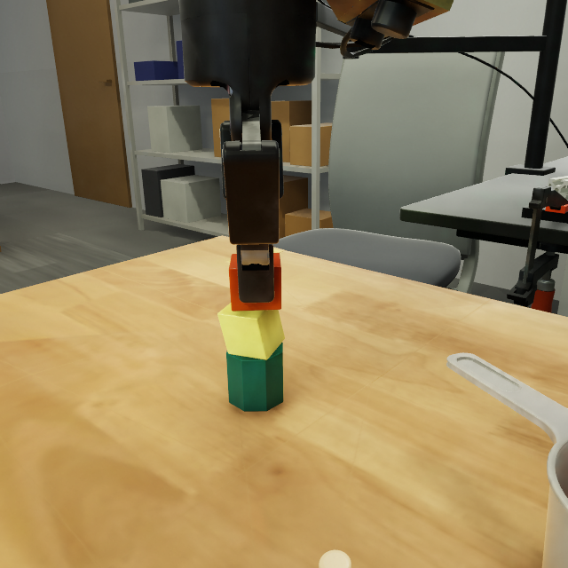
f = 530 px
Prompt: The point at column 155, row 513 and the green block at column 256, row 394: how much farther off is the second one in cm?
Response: 7.9 cm

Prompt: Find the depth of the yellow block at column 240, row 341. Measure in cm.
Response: 34.1 cm

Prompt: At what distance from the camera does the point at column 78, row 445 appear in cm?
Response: 32.3 cm

